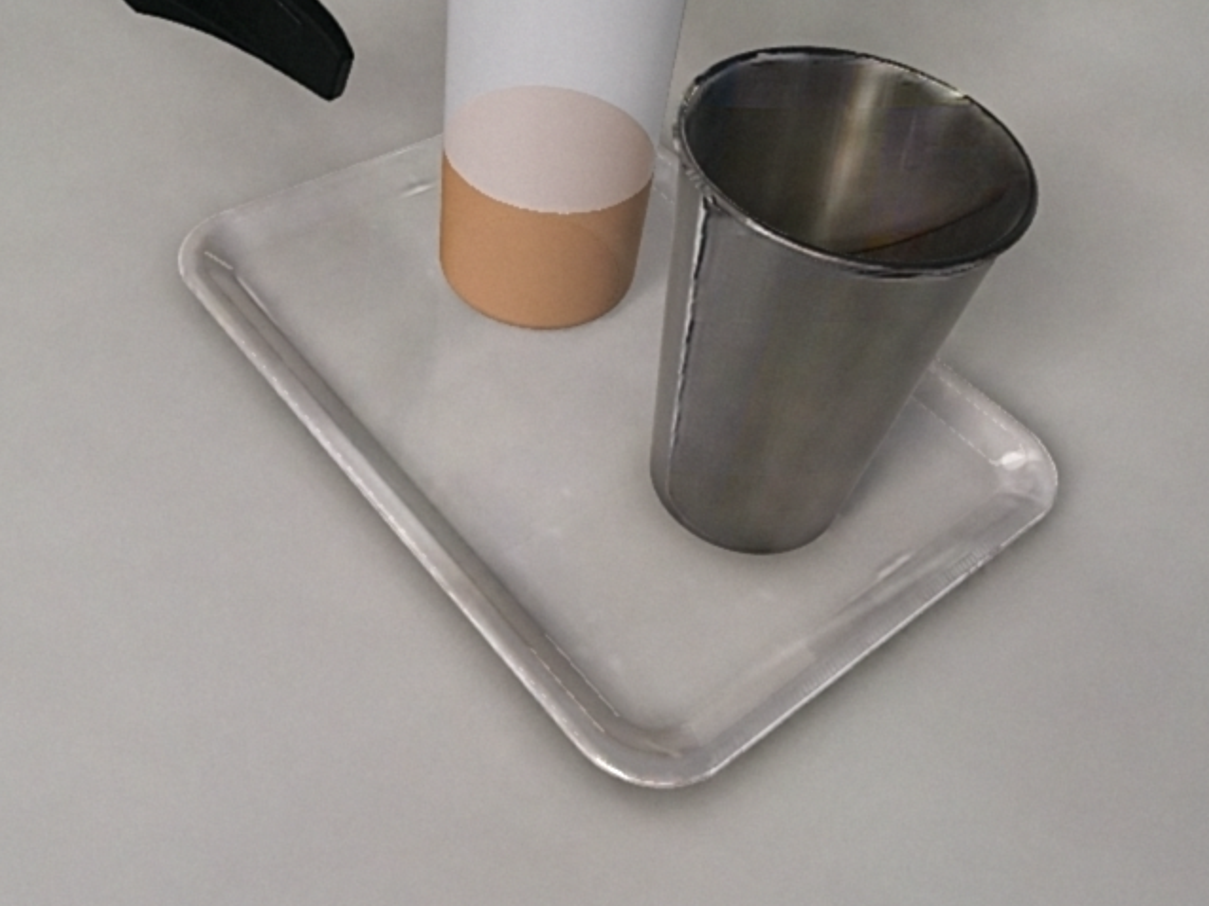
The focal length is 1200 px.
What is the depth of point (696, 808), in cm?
30.5
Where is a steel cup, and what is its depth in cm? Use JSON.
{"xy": [812, 306], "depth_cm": 26.9}
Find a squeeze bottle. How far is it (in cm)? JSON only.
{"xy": [590, 36], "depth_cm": 32.3}
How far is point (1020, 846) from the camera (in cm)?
30.9
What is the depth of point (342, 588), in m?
0.335
